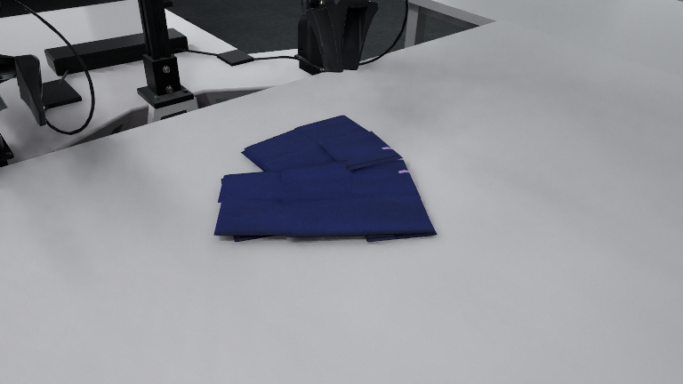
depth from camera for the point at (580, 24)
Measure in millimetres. 1295 millimetres.
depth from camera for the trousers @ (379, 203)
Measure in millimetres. 638 millimetres.
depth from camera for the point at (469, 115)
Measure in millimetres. 861 millimetres.
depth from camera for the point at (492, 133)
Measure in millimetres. 812 millimetres.
